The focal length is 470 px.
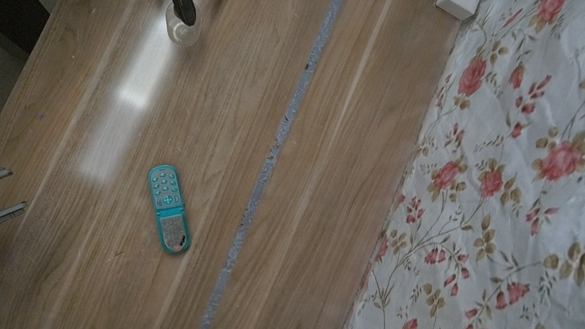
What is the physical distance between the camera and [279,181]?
3.021 feet

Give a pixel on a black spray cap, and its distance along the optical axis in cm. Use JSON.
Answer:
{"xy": [182, 6], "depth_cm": 71.0}

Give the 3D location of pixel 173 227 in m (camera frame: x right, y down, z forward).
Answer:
(-0.216, 0.114, 0.849)

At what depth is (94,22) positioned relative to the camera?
850 mm

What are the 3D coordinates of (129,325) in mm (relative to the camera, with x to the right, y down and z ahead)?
(-297, 292, 853)

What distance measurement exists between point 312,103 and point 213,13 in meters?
0.259

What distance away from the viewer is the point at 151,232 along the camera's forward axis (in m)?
0.865

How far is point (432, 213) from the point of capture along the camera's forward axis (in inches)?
33.72

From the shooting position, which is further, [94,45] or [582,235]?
[94,45]

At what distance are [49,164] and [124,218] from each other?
15.9 centimetres

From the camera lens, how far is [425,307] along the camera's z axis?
763 mm

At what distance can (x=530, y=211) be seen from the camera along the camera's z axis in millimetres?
630

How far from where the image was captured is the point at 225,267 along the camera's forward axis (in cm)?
89.4

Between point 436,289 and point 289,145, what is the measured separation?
37.9 cm

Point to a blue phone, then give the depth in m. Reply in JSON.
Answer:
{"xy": [171, 211], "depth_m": 0.849}

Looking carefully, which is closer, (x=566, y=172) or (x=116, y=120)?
(x=566, y=172)

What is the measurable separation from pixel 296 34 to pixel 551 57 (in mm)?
456

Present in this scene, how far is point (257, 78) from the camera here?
915mm

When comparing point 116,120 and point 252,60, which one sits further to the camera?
point 252,60
